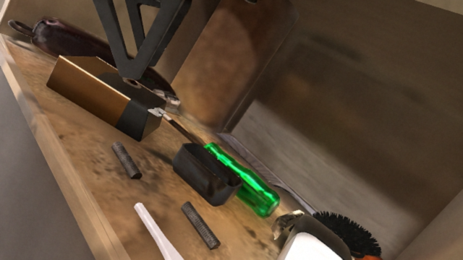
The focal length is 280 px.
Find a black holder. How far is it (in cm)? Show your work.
Pixel: (218, 180)
Endpoints: (178, 151), (233, 197)
Apparent size = √((233 − 178)² + (197 − 151)²) = 72 px
Physical size ≈ 5.8 cm
Depth = focal length × physical size / apparent size = 280 × 5.8 / 72 = 22.6 cm
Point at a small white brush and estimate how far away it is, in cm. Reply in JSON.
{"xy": [144, 214], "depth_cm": 15.7}
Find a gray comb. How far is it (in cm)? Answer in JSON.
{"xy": [258, 166], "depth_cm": 38.0}
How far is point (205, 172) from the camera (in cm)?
21.4
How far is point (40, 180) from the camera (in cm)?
16.5
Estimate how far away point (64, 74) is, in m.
0.223
